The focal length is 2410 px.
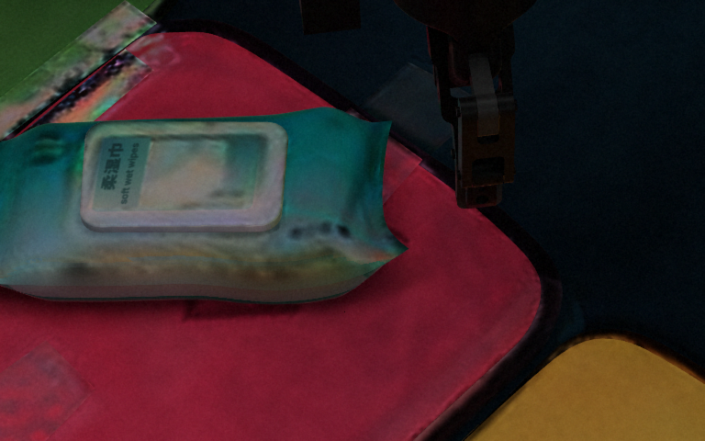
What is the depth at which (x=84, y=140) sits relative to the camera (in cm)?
121.4

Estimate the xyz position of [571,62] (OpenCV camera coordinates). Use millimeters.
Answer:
(118, -85, 1299)

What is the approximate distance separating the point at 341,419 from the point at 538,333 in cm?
10.7

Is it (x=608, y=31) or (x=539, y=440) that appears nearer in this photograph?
(x=539, y=440)

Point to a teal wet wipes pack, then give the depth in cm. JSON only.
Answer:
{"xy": [298, 176], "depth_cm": 119.7}

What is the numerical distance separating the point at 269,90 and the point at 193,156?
0.102 m

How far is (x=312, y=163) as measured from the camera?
3.940 feet

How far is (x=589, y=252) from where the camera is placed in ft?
4.006

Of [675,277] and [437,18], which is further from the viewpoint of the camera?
[675,277]

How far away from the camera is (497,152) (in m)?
1.092

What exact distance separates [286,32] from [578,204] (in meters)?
0.197

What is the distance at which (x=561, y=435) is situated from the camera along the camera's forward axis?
1152 millimetres

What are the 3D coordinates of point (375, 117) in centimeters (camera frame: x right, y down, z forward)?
(1.2, -5.5, 128.1)

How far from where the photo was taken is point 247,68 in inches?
51.26

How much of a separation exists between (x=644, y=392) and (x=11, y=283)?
1.035 ft

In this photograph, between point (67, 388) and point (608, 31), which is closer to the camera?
point (67, 388)

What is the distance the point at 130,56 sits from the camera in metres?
1.310

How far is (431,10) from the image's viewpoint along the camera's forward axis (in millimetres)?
1065
